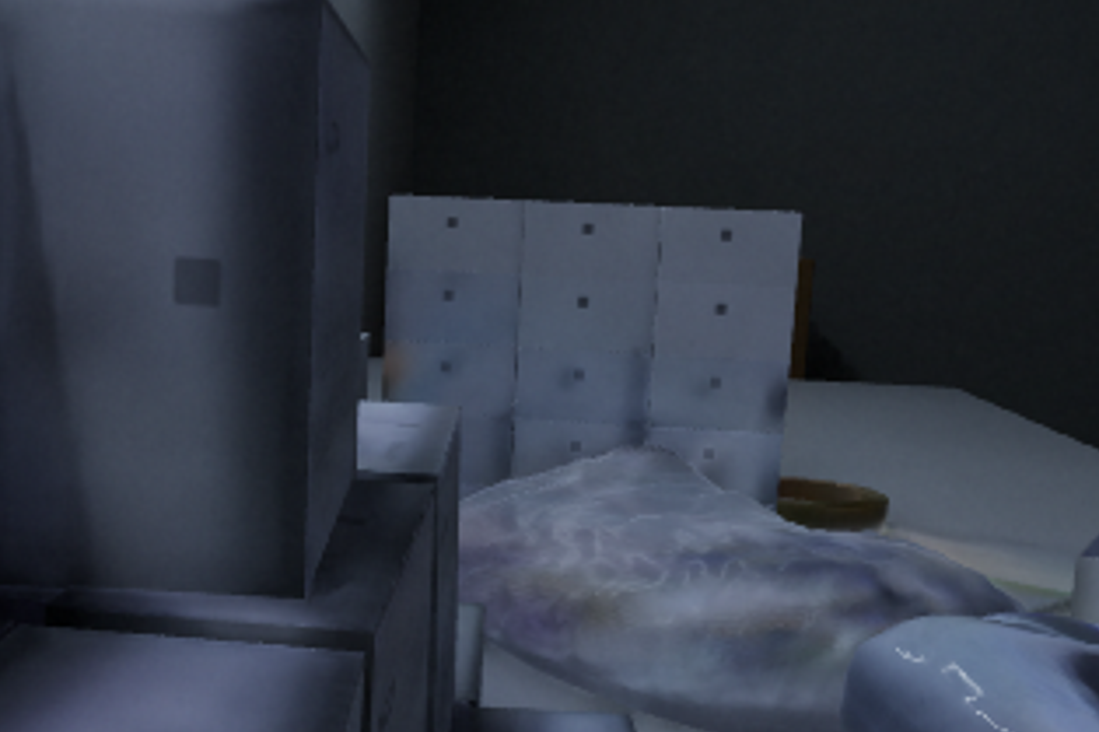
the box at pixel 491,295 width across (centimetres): 4.4
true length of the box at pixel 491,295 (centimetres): 8.1
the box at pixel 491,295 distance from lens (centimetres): 86.9
